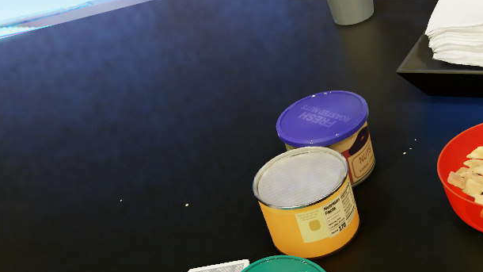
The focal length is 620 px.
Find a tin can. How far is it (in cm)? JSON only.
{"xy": [315, 197], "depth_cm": 51.5}
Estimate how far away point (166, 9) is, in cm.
117.4
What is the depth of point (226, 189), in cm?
66.6
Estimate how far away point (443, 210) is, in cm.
54.6
